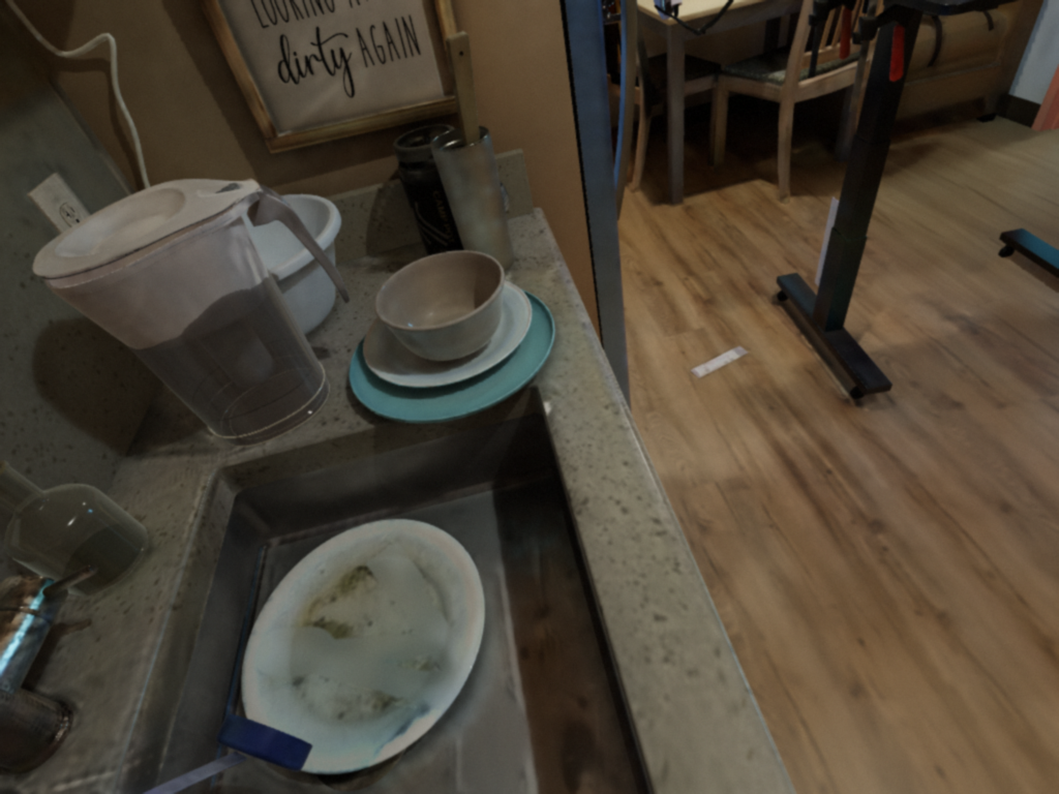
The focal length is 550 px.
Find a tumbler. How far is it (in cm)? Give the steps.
Position in the image: (477, 209)
Edges: (450, 207), (502, 194)
Size in pixels = sqrt((502 - 450)^2 + (207 - 194)^2) = 54 px
Real size: about 7.5 cm
Distance = focal length * real size / size in pixels = 550 * 7.5 / 54 = 76.4 cm
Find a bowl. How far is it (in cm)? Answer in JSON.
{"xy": [462, 295], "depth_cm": 73.9}
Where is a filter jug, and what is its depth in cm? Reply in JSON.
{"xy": [273, 379], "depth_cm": 61.2}
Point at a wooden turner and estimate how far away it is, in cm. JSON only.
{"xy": [469, 111], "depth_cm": 66.3}
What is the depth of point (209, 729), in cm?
56.1
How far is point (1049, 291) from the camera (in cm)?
178.6
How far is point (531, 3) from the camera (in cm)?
76.2
